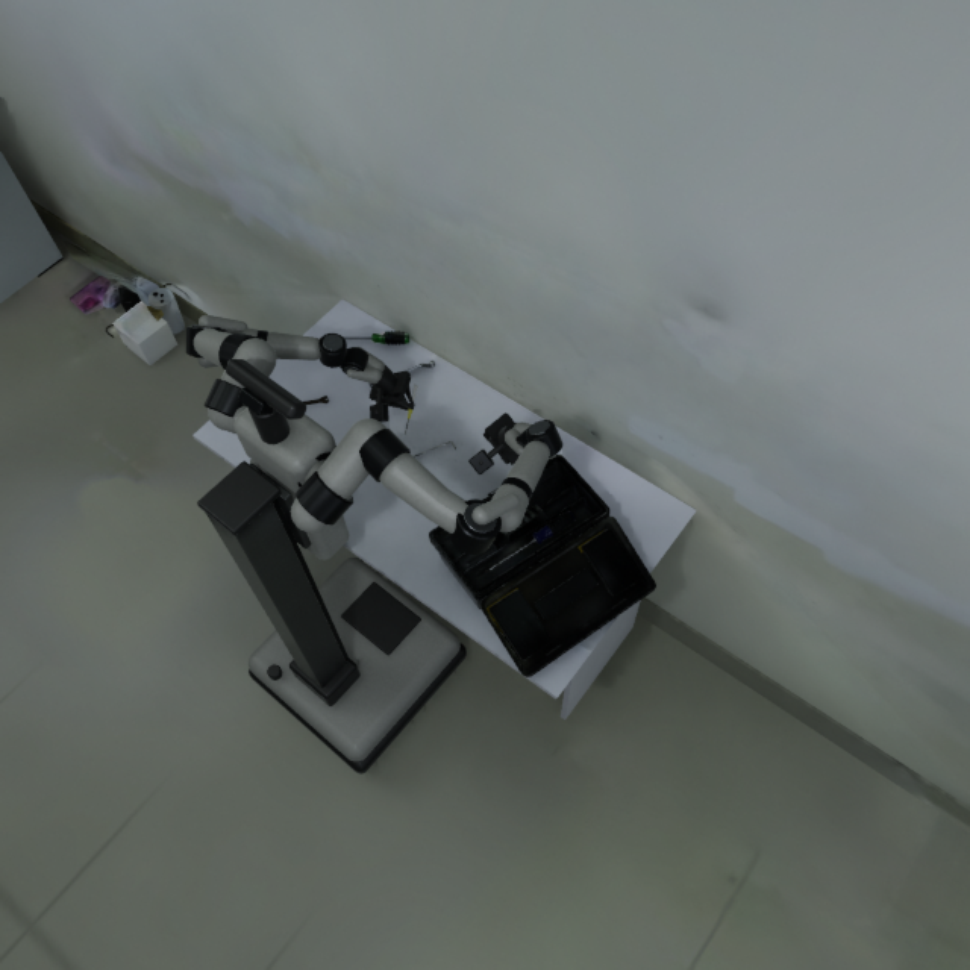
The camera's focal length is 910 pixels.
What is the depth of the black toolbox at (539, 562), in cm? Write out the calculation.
True size ≈ 38.4 cm
Edge pixels: (477, 606), (608, 514)
Apparent size = sqrt((608 - 477)^2 + (606 - 514)^2) = 160 px
Distance = focal length * true size / apparent size = 910 * 38.4 / 160 = 218.4 cm
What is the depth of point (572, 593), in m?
2.115
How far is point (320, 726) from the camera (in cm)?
259.4
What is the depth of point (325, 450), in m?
1.756
